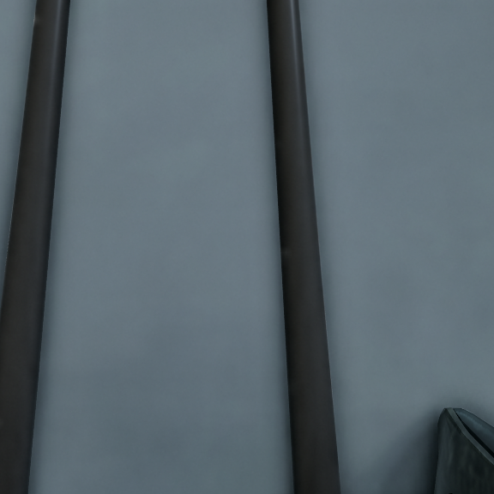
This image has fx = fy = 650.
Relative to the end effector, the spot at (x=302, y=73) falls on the right.
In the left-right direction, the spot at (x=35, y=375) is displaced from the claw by 0.020 metres left.
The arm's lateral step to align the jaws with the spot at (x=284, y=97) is 0.019 metres right.
